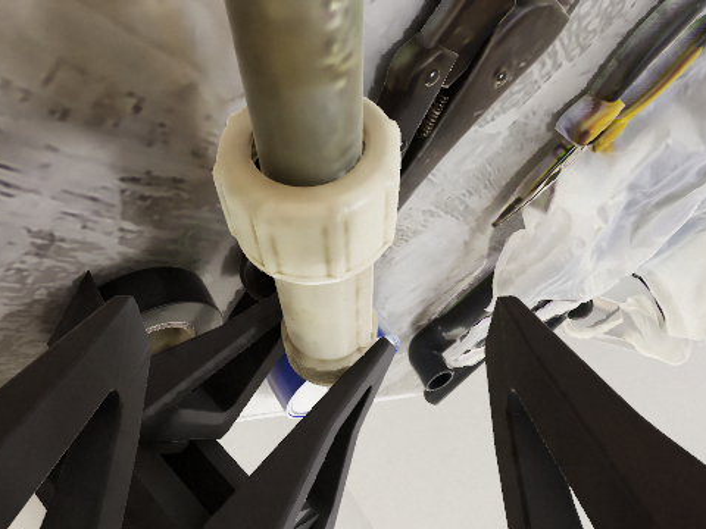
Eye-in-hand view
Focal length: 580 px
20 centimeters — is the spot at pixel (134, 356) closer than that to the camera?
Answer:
Yep
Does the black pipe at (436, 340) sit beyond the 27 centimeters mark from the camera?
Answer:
Yep
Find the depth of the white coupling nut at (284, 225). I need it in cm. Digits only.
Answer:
10.7
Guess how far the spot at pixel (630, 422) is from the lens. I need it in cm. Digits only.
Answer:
6.3
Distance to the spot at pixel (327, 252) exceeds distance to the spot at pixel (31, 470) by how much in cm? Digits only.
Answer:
5.0
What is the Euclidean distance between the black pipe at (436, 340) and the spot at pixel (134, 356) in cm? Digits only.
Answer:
37.3
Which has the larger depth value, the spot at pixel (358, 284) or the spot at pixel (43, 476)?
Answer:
spot at pixel (358, 284)
